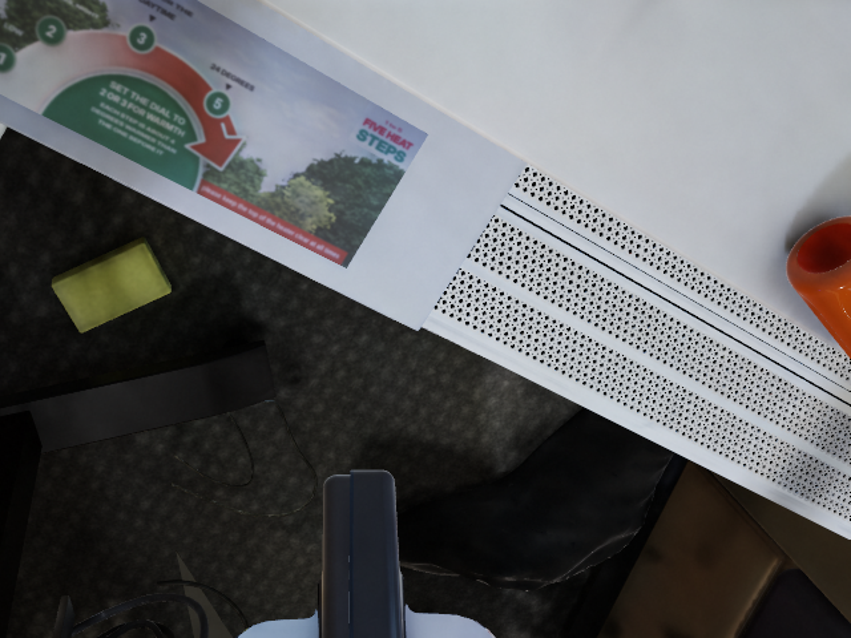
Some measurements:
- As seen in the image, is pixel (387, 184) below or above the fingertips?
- Pixel (387, 184) appears above the fingertips in the image.
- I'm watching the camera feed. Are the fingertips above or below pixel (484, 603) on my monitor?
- The fingertips appear above pixel (484, 603) in the image.
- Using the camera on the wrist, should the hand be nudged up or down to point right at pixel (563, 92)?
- The answer is up.
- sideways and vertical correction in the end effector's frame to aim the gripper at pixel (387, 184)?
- Shift 0.020 m to the right and 0.075 m down.
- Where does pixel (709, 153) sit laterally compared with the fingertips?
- 0.111 m to the right, roughly.
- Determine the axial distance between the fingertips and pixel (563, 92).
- Around 0.159 m to go.
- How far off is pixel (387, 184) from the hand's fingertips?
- The gap is 0.323 m.
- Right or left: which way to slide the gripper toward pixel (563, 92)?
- Easy: right.
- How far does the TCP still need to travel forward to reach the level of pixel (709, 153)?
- Pixel (709, 153): 0.165 m.
